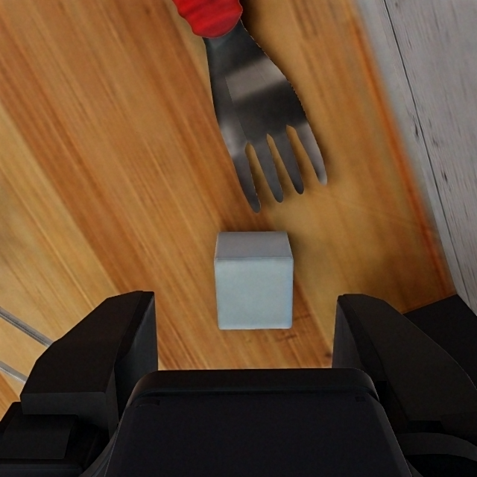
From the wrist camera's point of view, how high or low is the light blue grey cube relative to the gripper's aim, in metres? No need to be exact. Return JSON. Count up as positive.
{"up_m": 0.01}
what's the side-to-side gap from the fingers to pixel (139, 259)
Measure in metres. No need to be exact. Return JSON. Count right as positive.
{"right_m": -0.04}
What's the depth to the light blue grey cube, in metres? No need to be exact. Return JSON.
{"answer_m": 0.14}
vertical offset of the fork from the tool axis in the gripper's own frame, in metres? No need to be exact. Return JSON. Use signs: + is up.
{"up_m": 0.06}
